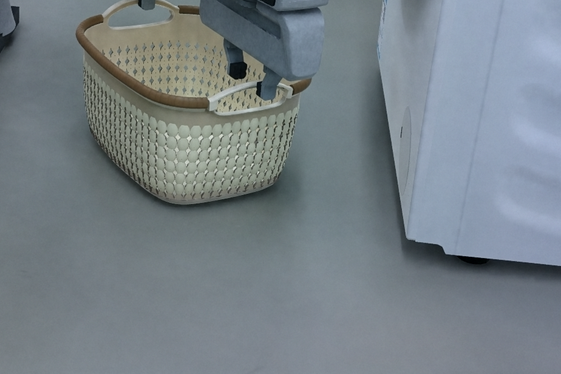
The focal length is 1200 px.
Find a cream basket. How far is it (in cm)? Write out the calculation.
Pixel: (169, 139)
Edge pixels: (75, 37), (282, 168)
Size in pixels = √((282 − 75)² + (168 − 37)²) = 245 px
True size ≈ 30.3 cm
Depth = focal length × true size ÷ size in pixels = 1200 × 30.3 ÷ 245 = 148.4 cm
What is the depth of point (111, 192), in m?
1.465
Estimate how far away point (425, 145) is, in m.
1.300
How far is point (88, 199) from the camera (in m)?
1.444
